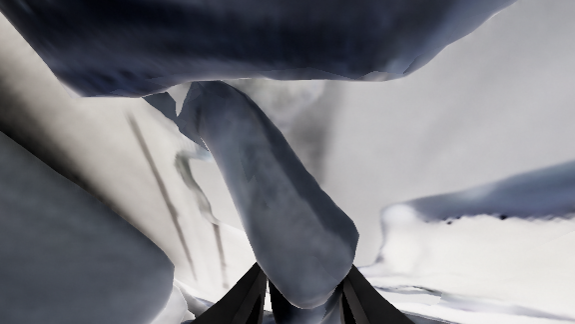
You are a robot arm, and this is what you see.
How far is the point at (320, 302) from me, looking through this camera?
(1) 7.1 centimeters
(2) 3.5 centimeters
-> 1
depth check: the point at (18, 210) vs the point at (372, 78), which is farther
(1) the point at (372, 78)
(2) the point at (18, 210)
-> 2
What's the distance from my viewpoint to the point at (49, 315)?
(1) 29.9 centimeters
(2) 7.7 centimeters
(3) 15.2 centimeters
(4) 3.9 centimeters
-> 3
Out of the point at (112, 273) and the point at (279, 232), which is closer in?
(1) the point at (279, 232)
(2) the point at (112, 273)
-> 1
The point at (47, 298) is how far from the camera?
(1) 15.6 centimeters
(2) 59.0 centimeters
(3) 30.3 centimeters
-> 1
Estimate the real-world distance between the point at (18, 210) and the point at (112, 273).
(1) 14.4 centimeters
(2) 7.9 centimeters
-> 2
